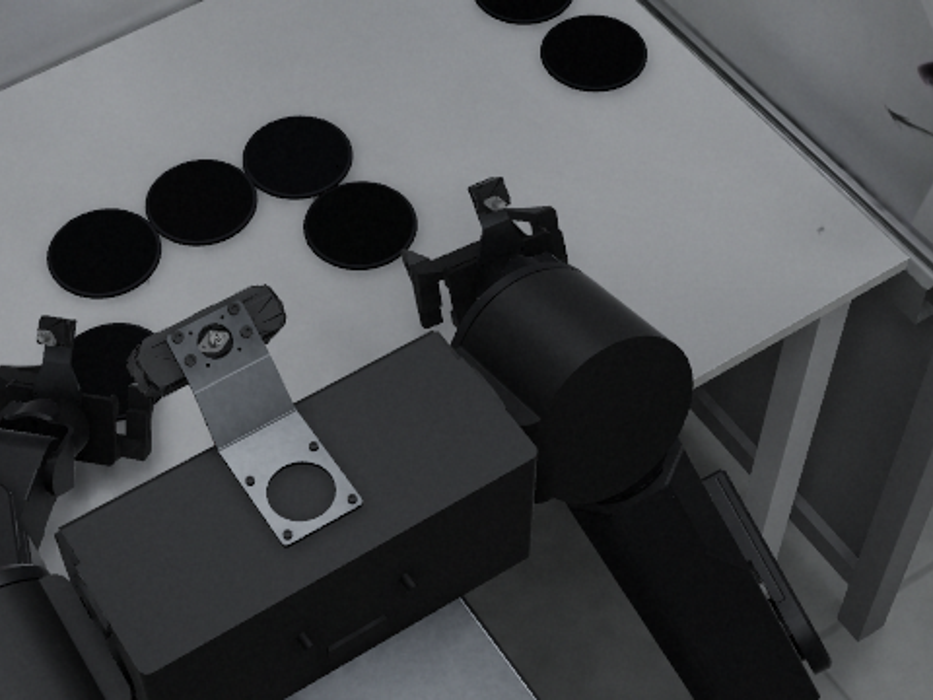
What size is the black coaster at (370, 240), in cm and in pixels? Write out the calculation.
Real size ~ 11.3 cm
Edges: (303, 225), (417, 225)
Size in pixels = 417 - 303 = 114 px
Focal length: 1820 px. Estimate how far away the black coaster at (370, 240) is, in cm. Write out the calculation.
Distance = focal length * real size / size in pixels = 1820 * 11.3 / 114 = 180.4 cm
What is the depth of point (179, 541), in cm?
102.2
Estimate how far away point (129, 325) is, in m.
1.734
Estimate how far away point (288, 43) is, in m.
1.958
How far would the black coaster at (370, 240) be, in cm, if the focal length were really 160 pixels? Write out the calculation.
Distance = focal length * real size / size in pixels = 160 * 11.3 / 114 = 15.9 cm
